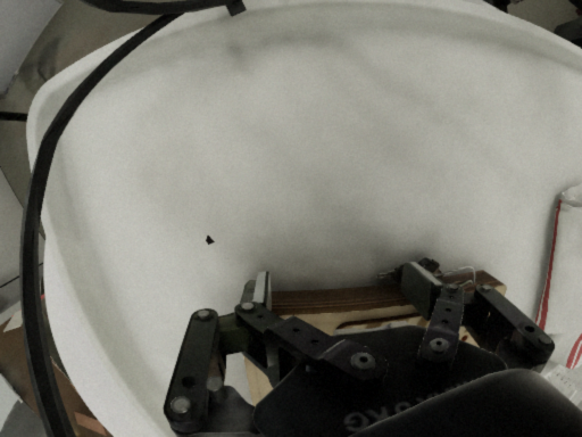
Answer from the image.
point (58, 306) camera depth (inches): 7
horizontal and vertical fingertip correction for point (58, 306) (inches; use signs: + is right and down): -10, 2
